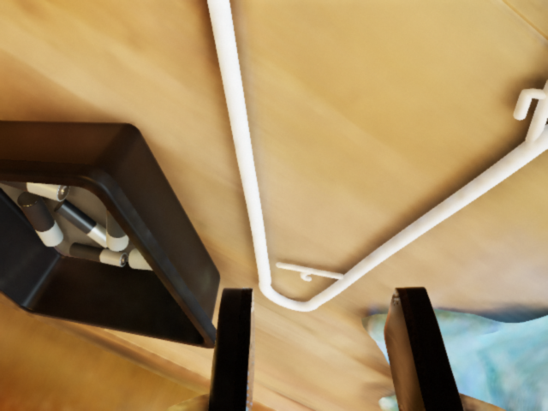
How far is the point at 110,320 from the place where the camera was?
361 mm

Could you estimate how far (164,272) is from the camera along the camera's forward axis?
26.0cm

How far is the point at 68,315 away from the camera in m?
0.37

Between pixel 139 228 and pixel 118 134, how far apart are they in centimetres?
4.6

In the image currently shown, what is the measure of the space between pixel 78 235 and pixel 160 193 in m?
0.13

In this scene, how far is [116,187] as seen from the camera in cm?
21.5

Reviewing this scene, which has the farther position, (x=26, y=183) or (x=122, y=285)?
(x=122, y=285)

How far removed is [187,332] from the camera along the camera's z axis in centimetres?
33.9

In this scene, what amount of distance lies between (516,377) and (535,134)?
0.18 m

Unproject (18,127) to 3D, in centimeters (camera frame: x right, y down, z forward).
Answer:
(-13.5, -4.1, 26.3)

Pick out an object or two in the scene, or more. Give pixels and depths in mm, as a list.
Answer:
- small battery (90, 228): 331 mm
- white hanger (470, 193): 210 mm

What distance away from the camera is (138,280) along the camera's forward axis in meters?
0.37

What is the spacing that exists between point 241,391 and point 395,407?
0.41m

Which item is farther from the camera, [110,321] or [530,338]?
[110,321]

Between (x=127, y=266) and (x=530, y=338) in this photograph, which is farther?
(x=127, y=266)

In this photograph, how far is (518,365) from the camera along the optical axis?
0.967 ft

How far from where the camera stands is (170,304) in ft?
1.16

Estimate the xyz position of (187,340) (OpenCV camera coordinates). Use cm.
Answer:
(-5.8, 9.1, 33.7)
